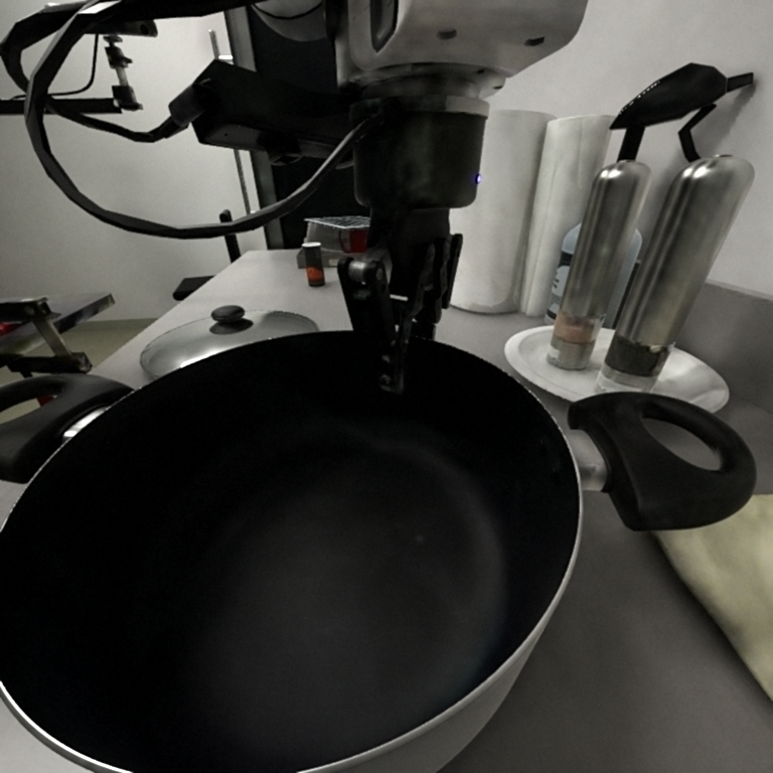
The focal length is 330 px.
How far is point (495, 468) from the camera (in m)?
0.236
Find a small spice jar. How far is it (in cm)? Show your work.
Pixel: (313, 266)
Edges: (312, 251), (317, 286)
Span in the image = √((317 - 312)² + (286 - 251)²) = 35 px
True span ≈ 7.6 cm
Depth = focal length × true span / span in the image = 330 × 7.6 / 35 = 71.7 cm
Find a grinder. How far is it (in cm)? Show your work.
Pixel: (571, 346)
Edges: (566, 370), (580, 316)
Span in the image = √((580 - 566)² + (370 - 316)²) = 56 px
True span ≈ 7.0 cm
Depth = focal length × true span / span in the image = 330 × 7.0 / 56 = 41.2 cm
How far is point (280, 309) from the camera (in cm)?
64.5
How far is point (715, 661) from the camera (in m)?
0.168
